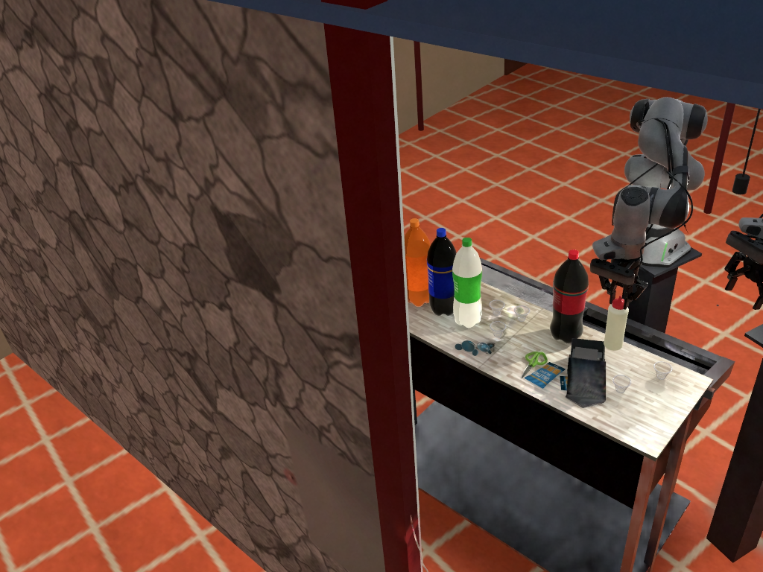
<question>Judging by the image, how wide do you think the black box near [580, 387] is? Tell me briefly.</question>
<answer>Approximately 11 centimeters.</answer>
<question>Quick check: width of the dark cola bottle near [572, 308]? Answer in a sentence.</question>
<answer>I'd put it at 10 centimeters.</answer>
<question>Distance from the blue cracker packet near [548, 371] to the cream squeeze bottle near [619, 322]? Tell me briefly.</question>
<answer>Estimated: 28 centimeters.</answer>
